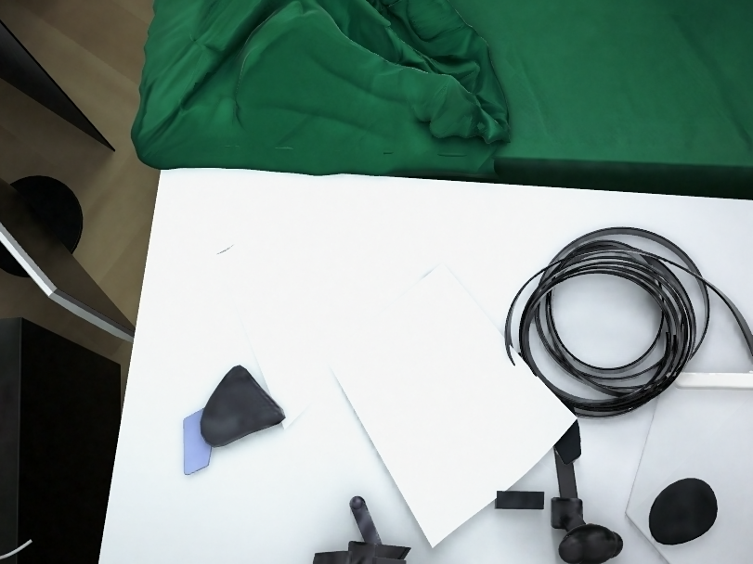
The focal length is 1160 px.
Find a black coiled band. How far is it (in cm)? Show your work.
Position in the image: (533, 304)
Endpoints: (524, 362), (704, 278)
Size in pixels = √((704 − 524)² + (362 − 278)²) = 199 px
Physical size ≈ 24.1 cm
Distance from the camera = focal length × physical size / size in pixels = 1160 × 24.1 / 199 = 140.5 cm
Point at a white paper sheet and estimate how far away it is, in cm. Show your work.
Position in the image: (461, 375)
Endpoints: (372, 320), (509, 487)
Size in pixels = √((509 − 372)² + (487 − 320)²) = 216 px
Physical size ≈ 27.2 cm
Distance from the camera = focal length × physical size / size in pixels = 1160 × 27.2 / 216 = 146.1 cm
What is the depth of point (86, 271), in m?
2.36
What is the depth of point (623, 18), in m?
1.47
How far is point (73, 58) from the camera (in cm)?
247.5
